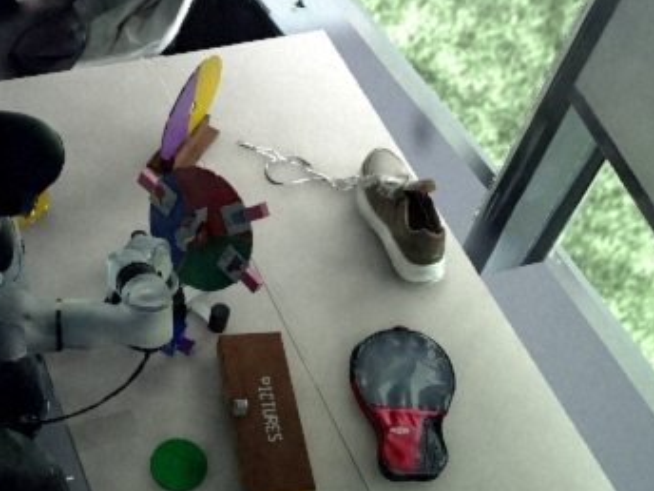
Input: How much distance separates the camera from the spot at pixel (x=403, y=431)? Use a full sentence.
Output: The distance from the camera to the spot at pixel (x=403, y=431) is 1.78 m.
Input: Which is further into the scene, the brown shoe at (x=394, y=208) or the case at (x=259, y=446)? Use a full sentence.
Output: Of the brown shoe at (x=394, y=208) and the case at (x=259, y=446), the camera is farther from the brown shoe.
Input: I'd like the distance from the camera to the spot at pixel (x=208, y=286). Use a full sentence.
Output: Looking through the camera, the spot at pixel (x=208, y=286) is about 1.80 m away.
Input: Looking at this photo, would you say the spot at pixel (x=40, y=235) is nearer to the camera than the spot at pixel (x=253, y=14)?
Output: Yes
